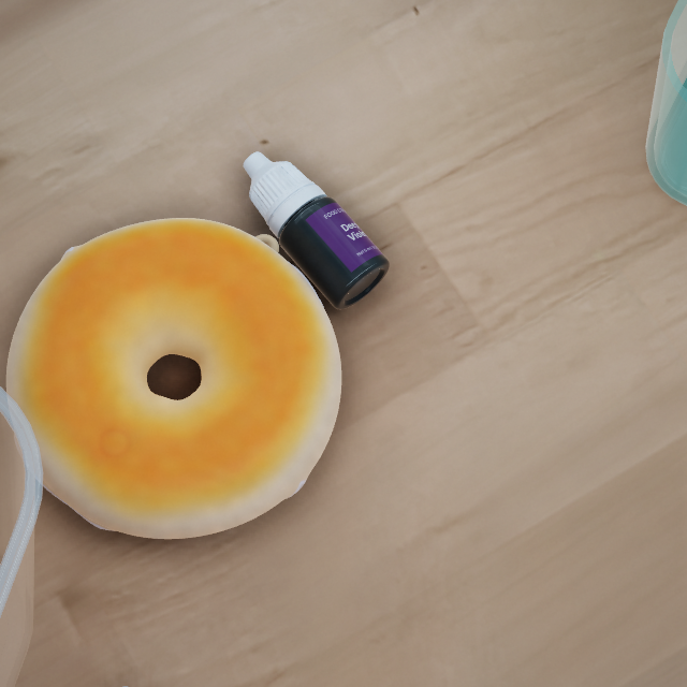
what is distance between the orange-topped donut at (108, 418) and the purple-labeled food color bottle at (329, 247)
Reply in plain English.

The distance of the orange-topped donut at (108, 418) from the purple-labeled food color bottle at (329, 247) is about 7.6 cm.

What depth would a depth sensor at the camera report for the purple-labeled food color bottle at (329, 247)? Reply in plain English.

The range from the camera to the purple-labeled food color bottle at (329, 247) is 64.9 cm.

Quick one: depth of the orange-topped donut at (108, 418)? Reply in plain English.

The scene depth at the orange-topped donut at (108, 418) is 61.7 cm.

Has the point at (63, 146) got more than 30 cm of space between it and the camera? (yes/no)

Yes

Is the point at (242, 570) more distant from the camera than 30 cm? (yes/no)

Yes

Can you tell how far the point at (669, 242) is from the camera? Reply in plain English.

Measured from the camera, the point at (669, 242) is 67.3 cm away.

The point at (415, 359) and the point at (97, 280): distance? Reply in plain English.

Taking depth into account, the point at (415, 359) and the point at (97, 280) are 8.9 cm apart.

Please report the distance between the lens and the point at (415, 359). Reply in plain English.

From where the picture was taken, the point at (415, 359) is about 65.9 cm away.

